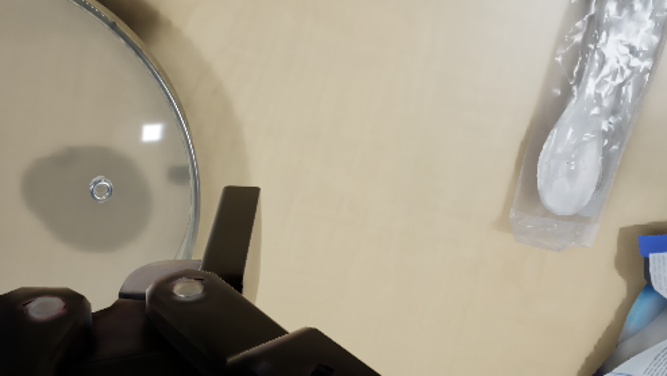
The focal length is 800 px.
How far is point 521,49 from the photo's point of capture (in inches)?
15.18

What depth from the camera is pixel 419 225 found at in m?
0.413

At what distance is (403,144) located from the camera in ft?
1.302

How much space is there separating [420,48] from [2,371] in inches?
12.26

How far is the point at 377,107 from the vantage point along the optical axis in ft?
1.278

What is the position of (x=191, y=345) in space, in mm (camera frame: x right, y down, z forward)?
(-18, 20, 103)

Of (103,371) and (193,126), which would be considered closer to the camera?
(103,371)

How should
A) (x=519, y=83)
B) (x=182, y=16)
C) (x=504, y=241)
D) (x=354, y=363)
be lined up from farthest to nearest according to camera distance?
(x=504, y=241)
(x=519, y=83)
(x=182, y=16)
(x=354, y=363)

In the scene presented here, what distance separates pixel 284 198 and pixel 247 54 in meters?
0.074

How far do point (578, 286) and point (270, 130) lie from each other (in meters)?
0.187

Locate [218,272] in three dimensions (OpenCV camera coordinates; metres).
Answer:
(-0.018, 0.013, 0.122)

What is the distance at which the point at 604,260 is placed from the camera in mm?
429

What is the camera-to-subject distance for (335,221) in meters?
0.408

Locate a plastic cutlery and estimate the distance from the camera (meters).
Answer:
(589, 152), 0.391 meters

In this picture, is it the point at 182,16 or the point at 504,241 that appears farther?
the point at 504,241

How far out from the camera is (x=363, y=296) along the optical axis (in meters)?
0.424

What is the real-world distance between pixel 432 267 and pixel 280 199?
3.51 inches

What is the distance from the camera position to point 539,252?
1.390 ft
